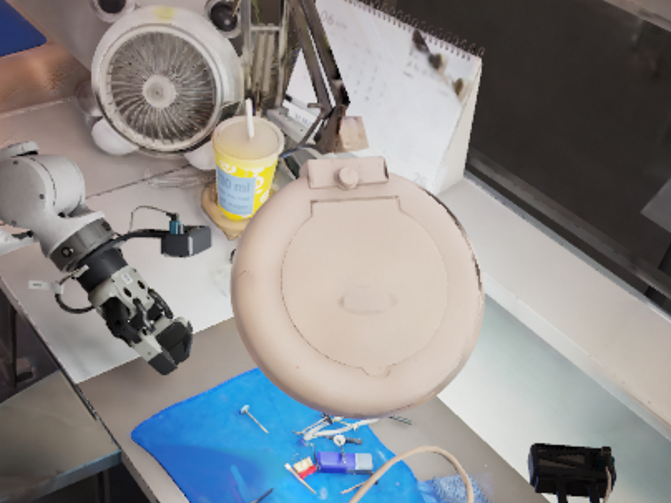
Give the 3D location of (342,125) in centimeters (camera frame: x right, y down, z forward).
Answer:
(0.7, -11.7, 81.0)

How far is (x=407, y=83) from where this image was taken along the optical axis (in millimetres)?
1133

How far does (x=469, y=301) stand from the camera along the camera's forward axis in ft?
2.516

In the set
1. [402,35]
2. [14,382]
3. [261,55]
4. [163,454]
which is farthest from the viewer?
[14,382]

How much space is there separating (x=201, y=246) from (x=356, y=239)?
0.252 metres

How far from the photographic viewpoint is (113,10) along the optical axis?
51.09 inches

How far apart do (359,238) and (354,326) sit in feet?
0.257

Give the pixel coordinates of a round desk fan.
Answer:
[146, 67]

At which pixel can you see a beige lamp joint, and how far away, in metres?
[357, 135], 0.811 metres

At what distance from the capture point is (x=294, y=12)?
35.91 inches

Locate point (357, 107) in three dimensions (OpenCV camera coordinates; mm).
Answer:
(30, -197, 1195)

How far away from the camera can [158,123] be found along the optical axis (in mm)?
1315

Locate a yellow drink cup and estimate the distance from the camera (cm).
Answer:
(251, 155), 117.3 cm

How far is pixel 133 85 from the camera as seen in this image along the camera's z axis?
134.2 centimetres

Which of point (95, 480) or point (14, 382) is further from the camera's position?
point (95, 480)

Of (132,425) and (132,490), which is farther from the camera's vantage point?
(132,490)

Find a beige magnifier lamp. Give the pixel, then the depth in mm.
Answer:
(394, 274), 754 mm

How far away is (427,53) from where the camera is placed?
1103 mm

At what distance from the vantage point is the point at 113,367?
1.036 m

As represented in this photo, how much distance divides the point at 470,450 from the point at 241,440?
0.268 meters

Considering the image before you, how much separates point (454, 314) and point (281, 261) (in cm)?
15.7
